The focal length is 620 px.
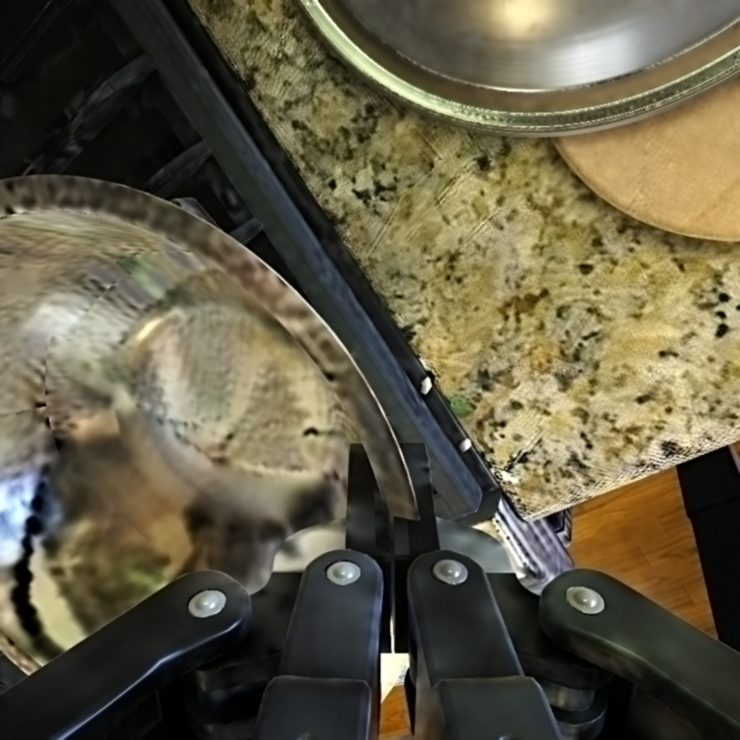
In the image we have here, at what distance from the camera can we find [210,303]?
0.161 metres

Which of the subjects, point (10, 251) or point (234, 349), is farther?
point (234, 349)

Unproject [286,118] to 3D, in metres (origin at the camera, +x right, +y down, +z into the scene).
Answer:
(-0.041, -0.124, 0.302)

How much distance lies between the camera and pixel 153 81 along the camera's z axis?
294mm

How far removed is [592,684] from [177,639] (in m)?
0.056

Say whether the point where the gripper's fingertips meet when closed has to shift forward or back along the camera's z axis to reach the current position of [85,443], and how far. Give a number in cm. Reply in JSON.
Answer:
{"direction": "forward", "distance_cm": 4.5}

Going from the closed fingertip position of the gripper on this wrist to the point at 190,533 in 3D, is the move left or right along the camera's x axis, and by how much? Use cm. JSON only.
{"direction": "left", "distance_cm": 5.8}

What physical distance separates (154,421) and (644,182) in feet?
0.693

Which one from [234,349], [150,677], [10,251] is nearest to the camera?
[150,677]

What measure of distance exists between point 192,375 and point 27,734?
0.370 feet

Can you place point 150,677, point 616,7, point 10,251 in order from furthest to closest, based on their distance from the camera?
1. point 616,7
2. point 10,251
3. point 150,677

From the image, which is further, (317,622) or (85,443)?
(85,443)

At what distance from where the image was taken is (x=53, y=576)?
0.566ft

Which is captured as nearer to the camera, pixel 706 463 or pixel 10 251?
pixel 10 251

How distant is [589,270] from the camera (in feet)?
0.922

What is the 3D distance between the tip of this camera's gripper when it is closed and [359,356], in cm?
17.0

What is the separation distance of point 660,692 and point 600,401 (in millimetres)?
238

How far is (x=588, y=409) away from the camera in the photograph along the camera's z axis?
302mm

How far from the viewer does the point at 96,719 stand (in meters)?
0.071

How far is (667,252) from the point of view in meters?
0.269

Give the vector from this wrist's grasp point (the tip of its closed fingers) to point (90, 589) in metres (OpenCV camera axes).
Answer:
(-0.083, 0.037, 0.038)

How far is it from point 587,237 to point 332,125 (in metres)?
0.131

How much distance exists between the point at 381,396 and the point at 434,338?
0.134 ft

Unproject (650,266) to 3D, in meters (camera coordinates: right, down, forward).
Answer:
(0.124, -0.046, 0.272)

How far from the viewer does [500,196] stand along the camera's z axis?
28.3 cm

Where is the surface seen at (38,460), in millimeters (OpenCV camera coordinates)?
(-95, 26, 176)

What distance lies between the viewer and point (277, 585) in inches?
3.80
